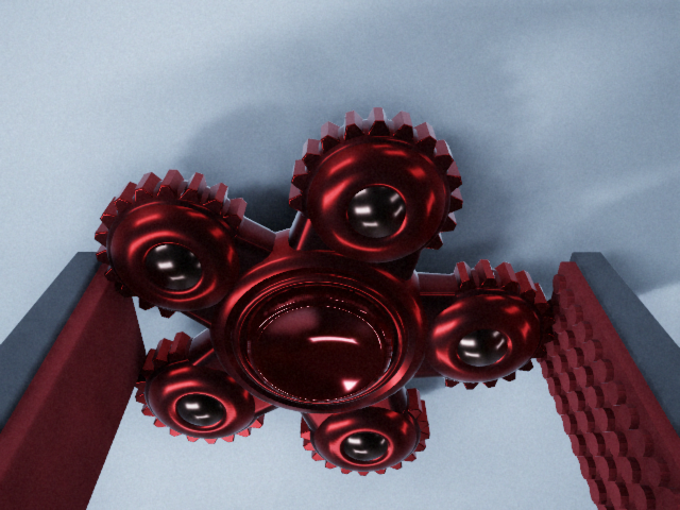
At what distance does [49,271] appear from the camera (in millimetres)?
108

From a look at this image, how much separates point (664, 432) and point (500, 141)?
49 mm

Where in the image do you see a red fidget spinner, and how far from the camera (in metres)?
[304, 304], 0.086 metres

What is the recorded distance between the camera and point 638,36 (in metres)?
0.085

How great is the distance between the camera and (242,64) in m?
0.087

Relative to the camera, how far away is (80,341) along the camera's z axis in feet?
0.258

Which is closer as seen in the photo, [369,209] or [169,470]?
[369,209]

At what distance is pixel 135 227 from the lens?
3.20 inches

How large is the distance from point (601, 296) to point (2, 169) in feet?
0.319

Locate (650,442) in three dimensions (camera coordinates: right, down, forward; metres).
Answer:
(0.036, 0.021, 0.066)

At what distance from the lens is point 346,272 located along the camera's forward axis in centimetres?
8.6

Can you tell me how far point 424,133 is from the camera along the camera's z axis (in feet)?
0.253

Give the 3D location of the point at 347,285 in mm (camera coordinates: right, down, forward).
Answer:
(1, 4, 86)

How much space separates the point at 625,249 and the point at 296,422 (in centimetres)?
7.8

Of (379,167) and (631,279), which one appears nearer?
(379,167)

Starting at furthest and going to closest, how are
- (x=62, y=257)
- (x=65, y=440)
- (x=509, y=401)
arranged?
1. (x=509, y=401)
2. (x=62, y=257)
3. (x=65, y=440)

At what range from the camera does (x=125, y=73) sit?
0.088 meters

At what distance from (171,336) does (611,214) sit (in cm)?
8.6
